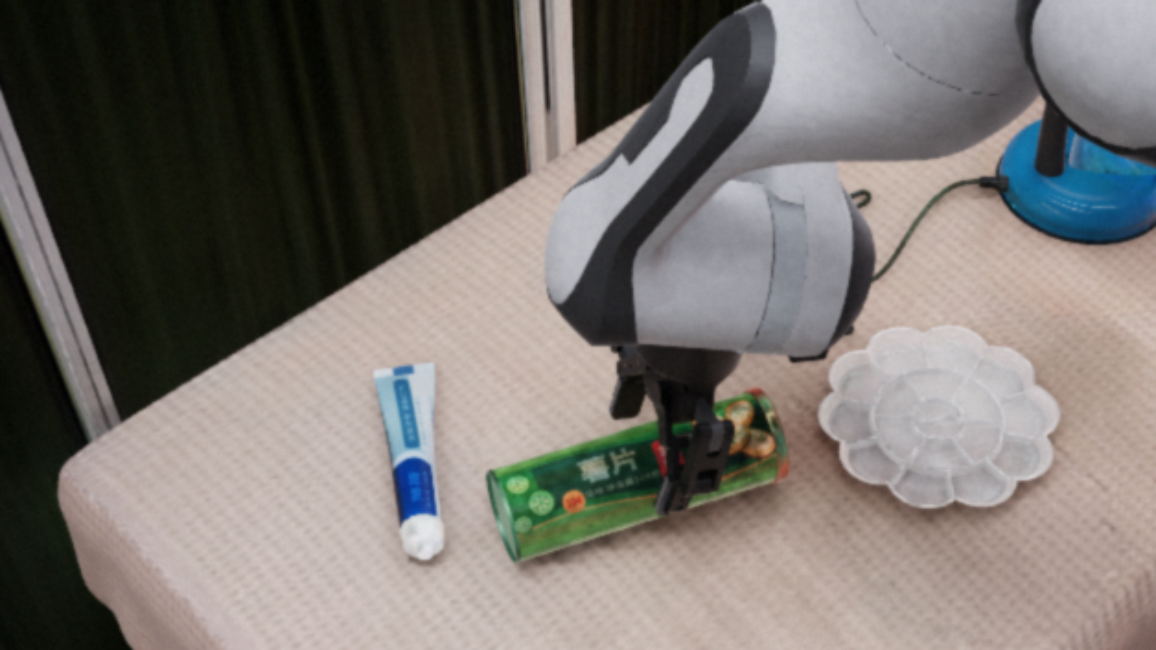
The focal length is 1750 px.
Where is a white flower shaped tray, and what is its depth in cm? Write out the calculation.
Position in the image: (902, 393)
Edge pixels: (819, 417), (1060, 417)
Size in pixels = 1060 - 819 = 241 px
Actual size: about 17.9 cm
Distance = focal length * actual size / size in pixels = 1750 * 17.9 / 241 = 130.0 cm
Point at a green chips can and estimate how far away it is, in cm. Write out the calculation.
Position in the image: (593, 481)
Edge pixels: (568, 446), (596, 537)
Size in pixels = sqrt((596 - 568)^2 + (537 - 446)^2) = 95 px
Actual size: about 6.7 cm
Distance = focal length * actual size / size in pixels = 1750 * 6.7 / 95 = 123.4 cm
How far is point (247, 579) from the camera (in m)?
1.238
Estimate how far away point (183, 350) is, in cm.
152.6
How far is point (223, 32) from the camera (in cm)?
135.9
